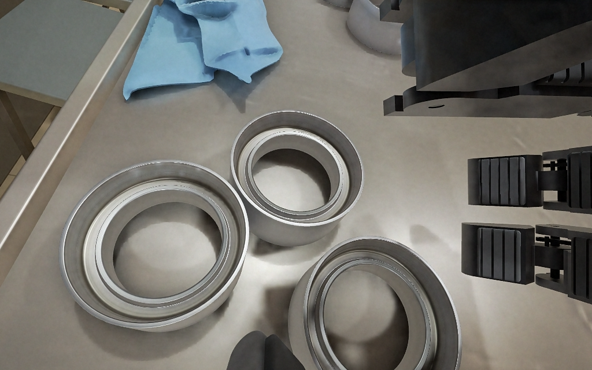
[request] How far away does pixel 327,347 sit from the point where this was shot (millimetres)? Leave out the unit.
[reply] 119
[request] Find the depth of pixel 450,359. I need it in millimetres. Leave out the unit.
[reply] 122
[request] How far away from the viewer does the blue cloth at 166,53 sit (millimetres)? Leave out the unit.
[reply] 204
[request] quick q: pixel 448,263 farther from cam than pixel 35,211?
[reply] Yep.
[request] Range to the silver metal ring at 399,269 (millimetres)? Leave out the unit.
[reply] 146
